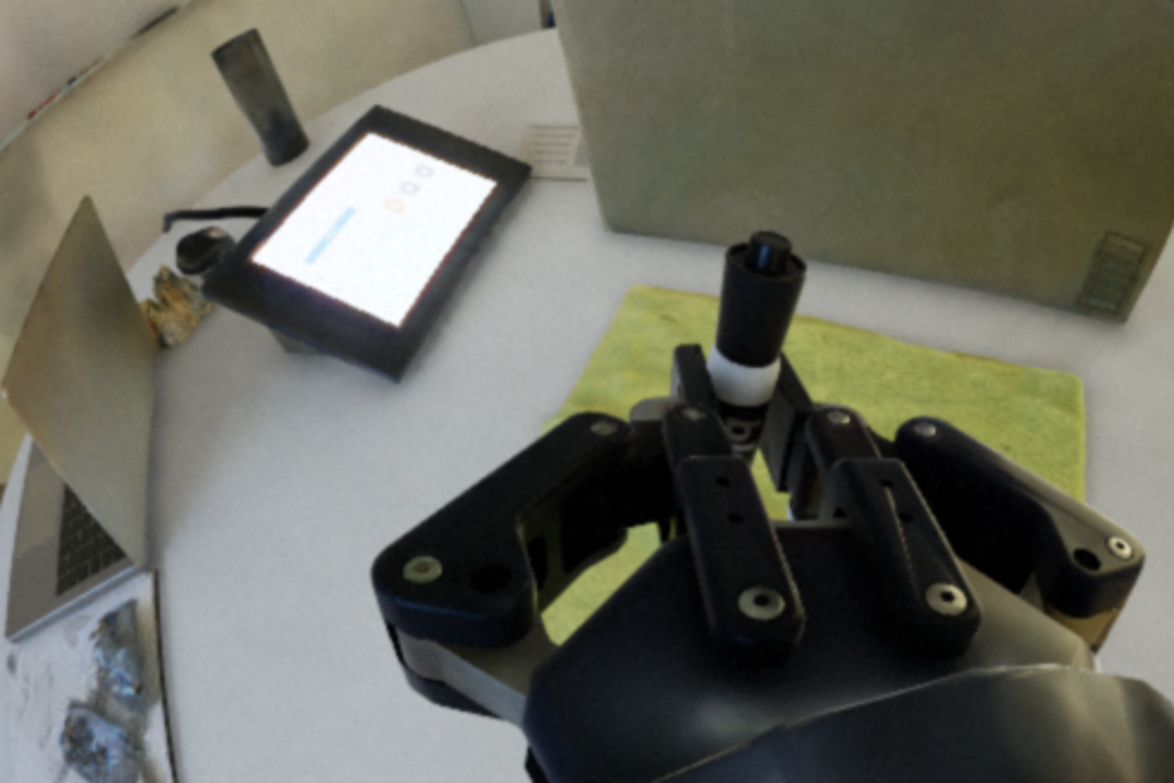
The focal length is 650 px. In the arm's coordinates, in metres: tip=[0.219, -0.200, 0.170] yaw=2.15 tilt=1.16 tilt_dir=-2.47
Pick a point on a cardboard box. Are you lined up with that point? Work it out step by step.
Cardboard box: pixel (1001, 108)
Where the gripper would land if lowered vertically: (737, 631)
Offset right in the image ≈ 0.214 m
Offset up in the image ≈ 0.254 m
Image right, in the arm's axes = (cos(yaw), sin(yaw)) = (cos(2.15), sin(2.15)) = (-0.547, 0.837)
Image up, in the arm's axes = (-sin(yaw), cos(yaw)) = (-0.837, -0.547)
Move = offset right · image right + offset up · image up = 0.214 · (-0.547, 0.837) + 0.254 · (-0.837, -0.547) = (-0.330, 0.040) m
Goal = tip + move = (0.219, -0.200) + (-0.330, 0.040) = (-0.111, -0.160) m
Distance to move = √((-0.330)² + 0.040²) = 0.332 m
Lined up (within 0.02 m)? 0.332 ≥ 0.02, so no
